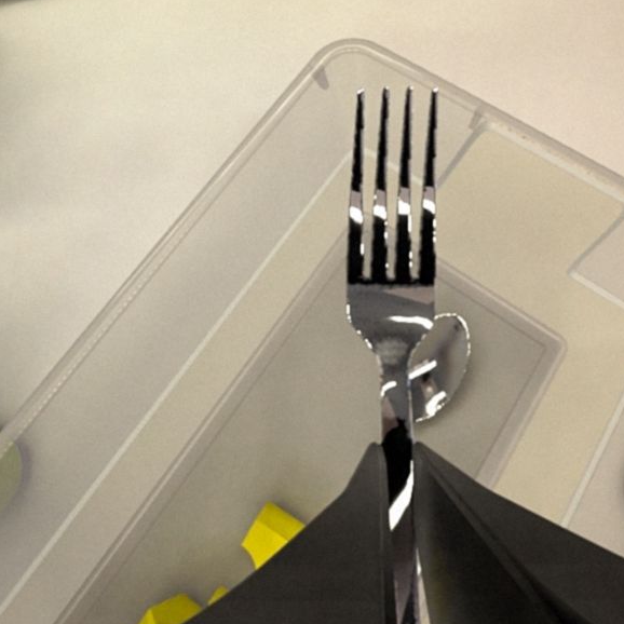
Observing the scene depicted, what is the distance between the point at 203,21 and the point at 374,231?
0.950 feet

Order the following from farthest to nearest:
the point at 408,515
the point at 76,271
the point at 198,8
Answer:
the point at 198,8 → the point at 76,271 → the point at 408,515

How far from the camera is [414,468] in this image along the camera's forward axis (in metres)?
0.091

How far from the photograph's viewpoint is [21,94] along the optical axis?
30.0cm

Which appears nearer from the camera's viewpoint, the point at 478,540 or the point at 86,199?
the point at 478,540

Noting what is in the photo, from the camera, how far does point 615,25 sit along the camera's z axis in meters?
0.256

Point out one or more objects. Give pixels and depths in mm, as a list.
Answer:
- silver fork (388, 306): 109 mm

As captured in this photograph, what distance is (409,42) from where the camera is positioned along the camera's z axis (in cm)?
27.3

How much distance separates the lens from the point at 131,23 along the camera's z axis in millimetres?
301

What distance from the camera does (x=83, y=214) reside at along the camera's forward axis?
0.918 ft

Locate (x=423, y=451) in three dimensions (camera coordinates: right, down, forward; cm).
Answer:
(2.5, 2.9, 8.5)

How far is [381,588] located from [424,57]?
32.6cm

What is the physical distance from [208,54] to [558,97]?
0.257 meters

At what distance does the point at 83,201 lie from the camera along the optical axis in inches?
11.07

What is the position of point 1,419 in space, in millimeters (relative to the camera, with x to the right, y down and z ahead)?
(-171, 58, 264)

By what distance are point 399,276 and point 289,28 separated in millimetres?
273

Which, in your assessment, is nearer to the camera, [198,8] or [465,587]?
[465,587]

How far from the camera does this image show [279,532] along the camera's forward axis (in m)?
0.206
